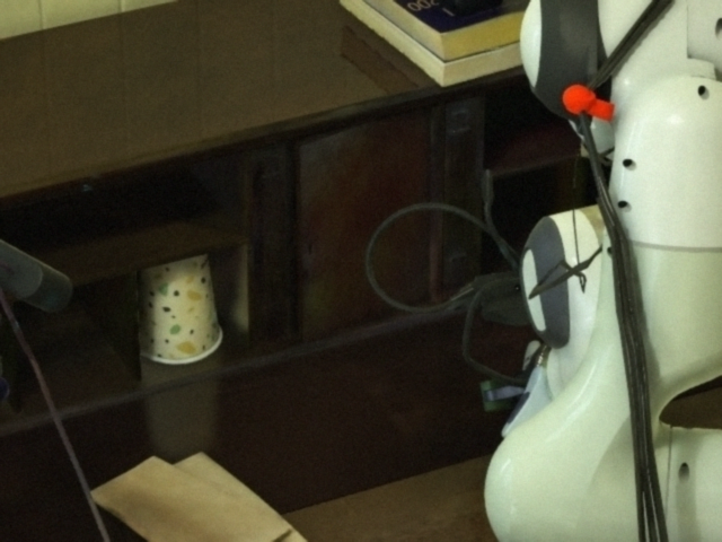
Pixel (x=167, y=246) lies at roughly 2.69m from the camera.
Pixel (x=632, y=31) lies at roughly 1.99m from the camera.
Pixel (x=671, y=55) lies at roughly 1.99m from the camera.
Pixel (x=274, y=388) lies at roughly 2.73m from the camera.
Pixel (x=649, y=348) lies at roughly 1.96m from the camera.
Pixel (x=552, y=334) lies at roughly 2.38m from the camera.
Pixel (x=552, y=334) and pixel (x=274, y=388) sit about 0.43m from each other.
